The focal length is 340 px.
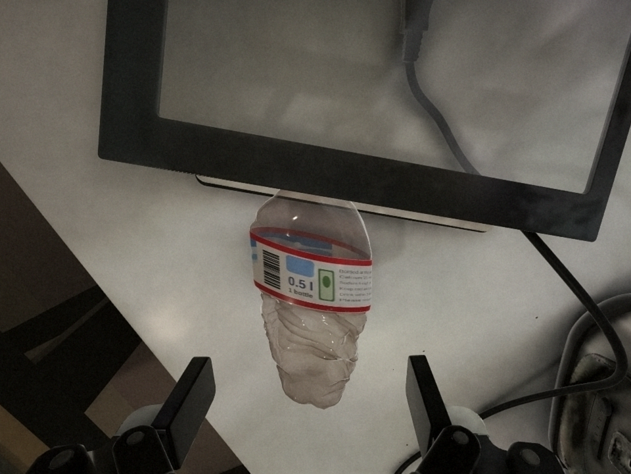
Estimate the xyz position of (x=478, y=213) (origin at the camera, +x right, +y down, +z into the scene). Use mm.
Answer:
(91, -13, 184)

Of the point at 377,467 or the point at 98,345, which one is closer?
the point at 377,467

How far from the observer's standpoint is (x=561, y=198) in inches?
7.16

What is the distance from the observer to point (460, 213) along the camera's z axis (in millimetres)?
184

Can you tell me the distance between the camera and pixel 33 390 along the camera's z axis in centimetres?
46.4

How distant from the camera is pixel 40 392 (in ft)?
1.541

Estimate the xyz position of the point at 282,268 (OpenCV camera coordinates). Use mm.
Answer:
(-20, 20, 213)

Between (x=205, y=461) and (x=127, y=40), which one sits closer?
(x=127, y=40)

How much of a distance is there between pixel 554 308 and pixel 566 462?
0.131 meters

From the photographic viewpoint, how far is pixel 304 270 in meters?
0.211

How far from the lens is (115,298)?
0.927 ft

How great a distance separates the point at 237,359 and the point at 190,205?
0.450ft

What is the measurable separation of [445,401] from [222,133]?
11.39 inches

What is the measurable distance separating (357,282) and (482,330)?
5.31 inches

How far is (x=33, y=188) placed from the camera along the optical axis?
10.06 inches

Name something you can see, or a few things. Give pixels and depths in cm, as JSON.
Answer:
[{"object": "crushed water bottle", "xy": [313, 342], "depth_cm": 22.9}, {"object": "black power cord", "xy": [582, 293], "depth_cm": 18.7}]

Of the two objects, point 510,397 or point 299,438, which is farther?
point 299,438

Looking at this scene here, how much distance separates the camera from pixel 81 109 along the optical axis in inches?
9.27
